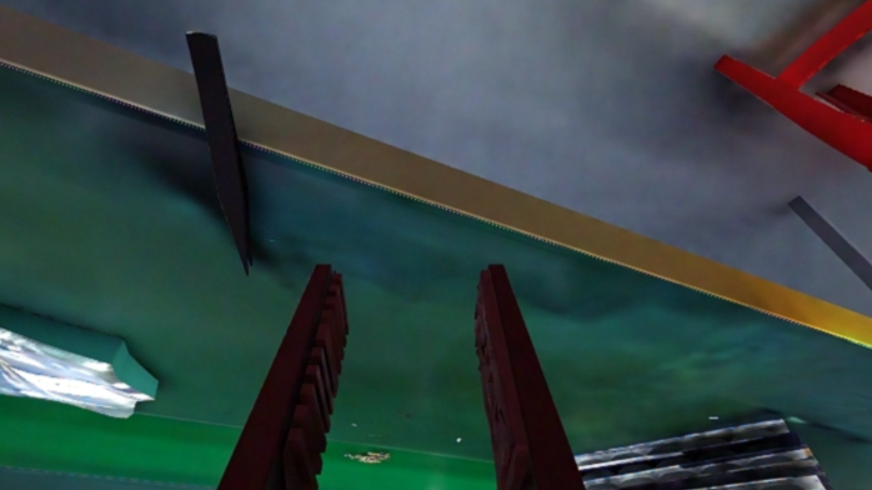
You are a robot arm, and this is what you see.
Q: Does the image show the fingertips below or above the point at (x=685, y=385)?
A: In the image, the fingertips are above the point at (x=685, y=385).
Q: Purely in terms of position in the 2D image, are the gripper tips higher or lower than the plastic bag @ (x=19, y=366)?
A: The gripper tips are higher in the 2D image.
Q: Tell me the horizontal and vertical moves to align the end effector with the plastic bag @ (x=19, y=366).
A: 0.273 meters to the left and 0.161 meters down in the gripper frame.
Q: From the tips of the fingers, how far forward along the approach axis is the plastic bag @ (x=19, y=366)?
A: Around 0.097 meters to go.
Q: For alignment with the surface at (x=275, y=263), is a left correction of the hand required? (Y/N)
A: Y
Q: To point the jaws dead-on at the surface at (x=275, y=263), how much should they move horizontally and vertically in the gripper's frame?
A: The sideways and vertical offset from the gripper's axis to the surface at (x=275, y=263) is 0.075 meters to the left and 0.062 meters down.
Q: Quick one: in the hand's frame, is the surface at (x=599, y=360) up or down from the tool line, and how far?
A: Just 0.170 meters down.
